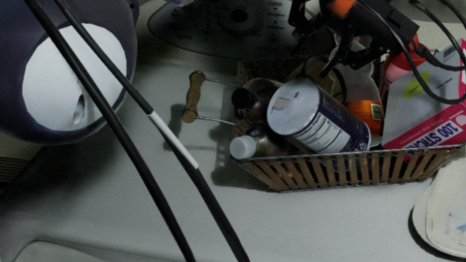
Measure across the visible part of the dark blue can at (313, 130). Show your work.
Physical size ≈ 8.3 cm
Edges: (299, 148), (338, 101)
Apparent size = √((338 - 299)² + (148 - 101)²) = 61 px
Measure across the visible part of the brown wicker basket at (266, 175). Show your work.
Physical size ≈ 27.2 cm
Edges: (252, 174), (444, 162)
Apparent size = √((444 - 252)² + (174 - 162)²) = 192 px
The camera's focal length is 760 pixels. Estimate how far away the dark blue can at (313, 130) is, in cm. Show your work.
Depth = focal length · physical size / apparent size = 760 · 8.3 / 61 = 103.4 cm
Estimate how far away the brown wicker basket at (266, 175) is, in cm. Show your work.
Depth = focal length · physical size / apparent size = 760 · 27.2 / 192 = 107.7 cm
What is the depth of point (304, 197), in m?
1.10
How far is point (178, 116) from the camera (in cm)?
128.4
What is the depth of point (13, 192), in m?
1.13
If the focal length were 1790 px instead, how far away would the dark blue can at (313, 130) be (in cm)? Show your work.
Depth = focal length · physical size / apparent size = 1790 · 8.3 / 61 = 243.6 cm
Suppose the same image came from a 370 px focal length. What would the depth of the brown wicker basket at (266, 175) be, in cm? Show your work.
Depth = focal length · physical size / apparent size = 370 · 27.2 / 192 = 52.4 cm
